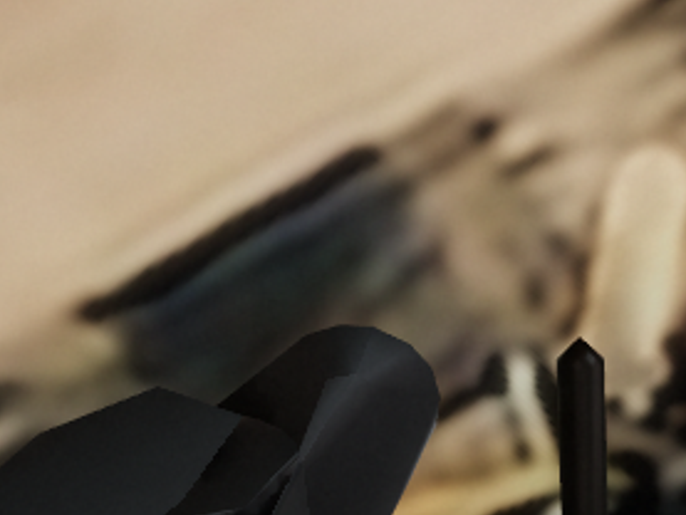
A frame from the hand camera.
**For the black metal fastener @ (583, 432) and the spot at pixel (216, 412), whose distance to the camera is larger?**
black metal fastener @ (583, 432)

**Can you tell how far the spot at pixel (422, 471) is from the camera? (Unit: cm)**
14.1

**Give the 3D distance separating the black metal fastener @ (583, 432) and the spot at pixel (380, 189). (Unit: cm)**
2.4

